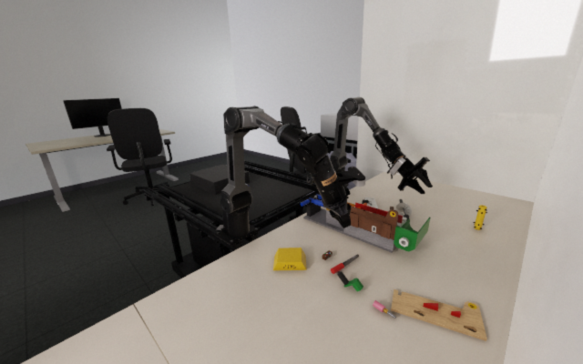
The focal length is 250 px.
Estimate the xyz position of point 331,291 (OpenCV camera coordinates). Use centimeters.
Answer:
(10.4, 28.9, 66.4)

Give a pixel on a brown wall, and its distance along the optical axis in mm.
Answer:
[363,223], 847 mm

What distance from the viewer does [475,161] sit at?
4.036ft

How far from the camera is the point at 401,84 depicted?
1365 mm

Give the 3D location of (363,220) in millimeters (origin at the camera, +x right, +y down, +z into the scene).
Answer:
(242, 129, 844)

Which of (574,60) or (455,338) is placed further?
(574,60)

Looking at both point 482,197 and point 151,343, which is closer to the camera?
point 151,343

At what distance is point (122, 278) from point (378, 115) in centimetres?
209.1

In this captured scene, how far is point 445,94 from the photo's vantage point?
123.5cm

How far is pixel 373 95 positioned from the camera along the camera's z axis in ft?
4.88

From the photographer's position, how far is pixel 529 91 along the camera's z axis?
1.03m

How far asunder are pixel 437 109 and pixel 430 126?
9.1 cm

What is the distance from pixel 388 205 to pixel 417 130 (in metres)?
0.52

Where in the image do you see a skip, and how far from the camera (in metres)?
(283, 255), 0.768 metres

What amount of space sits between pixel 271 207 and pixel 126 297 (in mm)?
1288

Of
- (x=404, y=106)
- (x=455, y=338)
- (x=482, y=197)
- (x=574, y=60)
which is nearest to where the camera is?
(x=455, y=338)

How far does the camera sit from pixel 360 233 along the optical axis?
86.7cm

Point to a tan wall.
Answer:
[411, 309]

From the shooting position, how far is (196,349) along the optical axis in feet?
1.72

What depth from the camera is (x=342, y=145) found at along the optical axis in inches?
46.87
